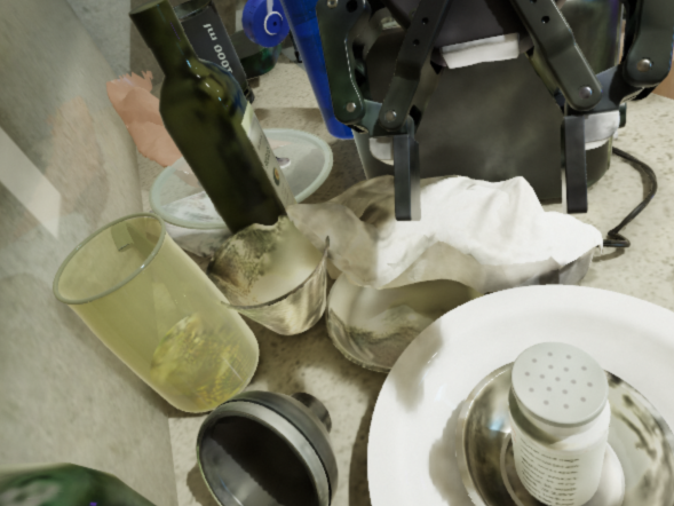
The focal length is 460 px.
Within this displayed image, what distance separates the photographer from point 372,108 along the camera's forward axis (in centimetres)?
20.3

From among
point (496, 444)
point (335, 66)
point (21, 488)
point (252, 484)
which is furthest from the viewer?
point (252, 484)

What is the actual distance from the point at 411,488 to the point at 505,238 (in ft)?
0.564

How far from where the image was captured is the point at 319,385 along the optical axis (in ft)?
1.248

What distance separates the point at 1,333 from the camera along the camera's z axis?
256 mm

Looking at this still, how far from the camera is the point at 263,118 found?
0.771 m

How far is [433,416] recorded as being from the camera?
12.34 inches

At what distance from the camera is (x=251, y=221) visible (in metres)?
0.429

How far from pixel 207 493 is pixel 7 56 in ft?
1.506

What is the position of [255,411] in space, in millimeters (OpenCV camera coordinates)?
(-47, 92, 274)

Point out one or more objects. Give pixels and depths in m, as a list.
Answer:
- glass jug [217,358]: 0.362 m
- small steel bowl [478,436]: 0.298 m
- spice jar [567,377]: 0.211 m
- dark bottle [221,112]: 0.354 m

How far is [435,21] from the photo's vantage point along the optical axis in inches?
7.12

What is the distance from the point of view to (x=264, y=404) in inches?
11.02

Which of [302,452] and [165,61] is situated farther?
[165,61]

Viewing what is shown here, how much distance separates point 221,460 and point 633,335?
0.931 feet

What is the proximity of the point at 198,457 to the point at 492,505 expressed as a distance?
18.4 cm

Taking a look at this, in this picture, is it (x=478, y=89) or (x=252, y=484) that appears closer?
(x=252, y=484)

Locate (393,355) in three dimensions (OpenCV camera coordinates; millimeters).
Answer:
(45, 82, 376)
